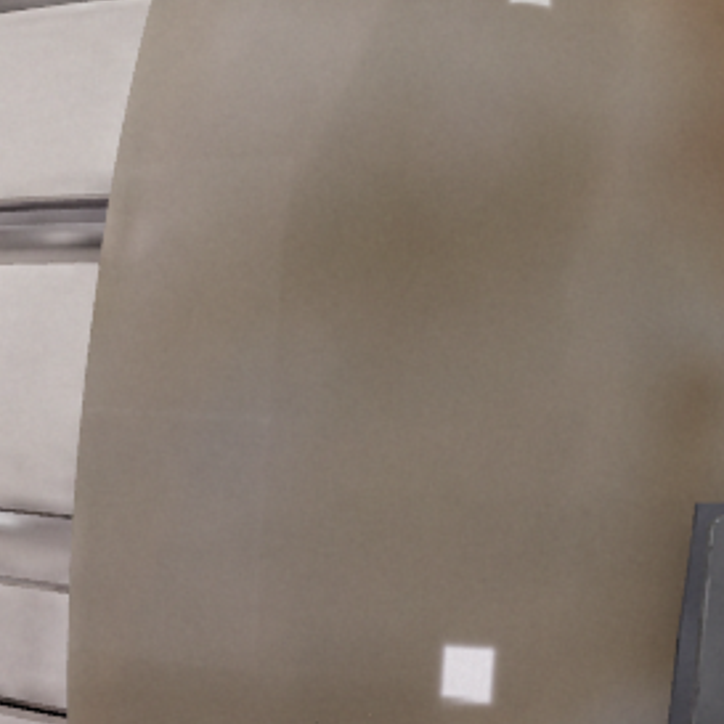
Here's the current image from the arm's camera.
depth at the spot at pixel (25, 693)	0.087 meters
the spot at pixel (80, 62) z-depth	0.103 meters
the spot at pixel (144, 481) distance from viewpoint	0.090 meters
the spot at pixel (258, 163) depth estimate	0.096 meters
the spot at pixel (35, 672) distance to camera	0.088 meters
